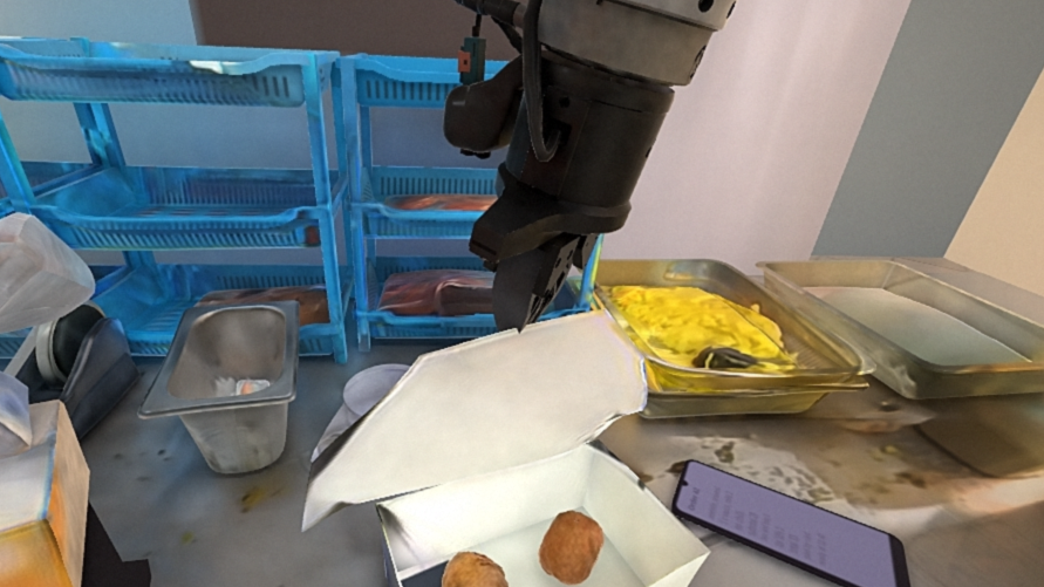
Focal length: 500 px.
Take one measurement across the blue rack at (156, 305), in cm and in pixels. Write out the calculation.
Physical size ≈ 36.2 cm
Edges: (140, 355), (151, 43)
Size in pixels = sqrt((151 - 140)^2 + (355 - 43)^2) = 312 px
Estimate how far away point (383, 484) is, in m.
0.32
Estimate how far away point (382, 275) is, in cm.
77.7
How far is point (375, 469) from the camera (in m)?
0.31
